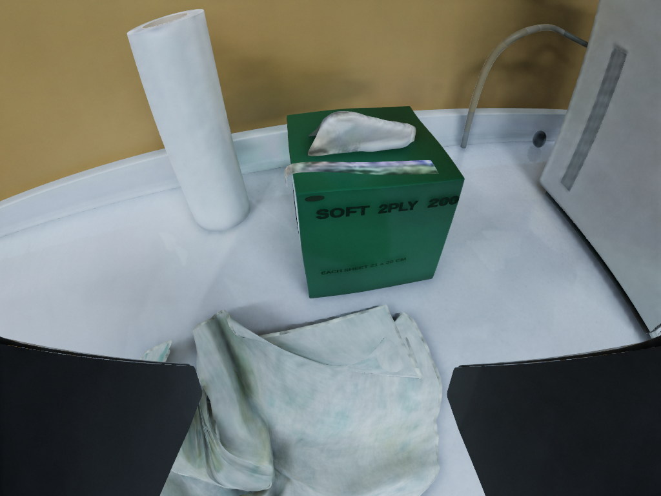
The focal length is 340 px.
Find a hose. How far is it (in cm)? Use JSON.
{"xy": [474, 99], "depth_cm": 37.8}
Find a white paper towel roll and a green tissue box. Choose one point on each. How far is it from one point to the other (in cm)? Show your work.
White paper towel roll: pixel (172, 62), depth ~ 21.0 cm
Green tissue box: pixel (380, 228), depth ~ 24.4 cm
Gap across the image ~ 19.7 cm
Depth gap = 24.4 - 21.0 = 3.4 cm
Distance = sqrt(gap across the image**2 + depth gap**2) = sqrt(19.7**2 + 3.4**2) = 20.0 cm
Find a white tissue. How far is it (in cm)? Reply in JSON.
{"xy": [354, 126], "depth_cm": 21.9}
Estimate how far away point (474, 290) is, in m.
0.30
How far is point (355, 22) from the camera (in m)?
0.33
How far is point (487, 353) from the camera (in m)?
0.26
